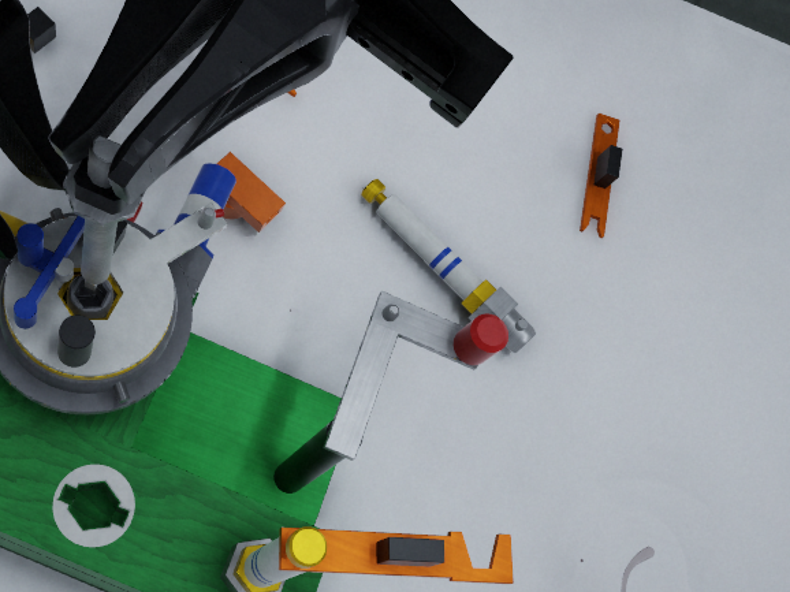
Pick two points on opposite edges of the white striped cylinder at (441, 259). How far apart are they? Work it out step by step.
Real size ≈ 10.9 cm
Edge pixels: (367, 185), (526, 344)
Size in pixels = sqrt((526 - 367)^2 + (344 - 185)^2) = 225 px
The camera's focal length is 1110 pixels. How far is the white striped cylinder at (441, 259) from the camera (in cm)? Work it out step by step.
Depth = focal length * real size / size in pixels = 1110 * 10.9 / 225 = 53.8 cm
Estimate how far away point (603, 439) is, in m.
0.544
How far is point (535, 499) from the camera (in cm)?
52.5
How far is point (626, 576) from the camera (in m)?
0.520
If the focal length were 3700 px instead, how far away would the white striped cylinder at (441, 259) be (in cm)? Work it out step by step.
Depth = focal length * real size / size in pixels = 3700 * 10.9 / 225 = 179.2 cm
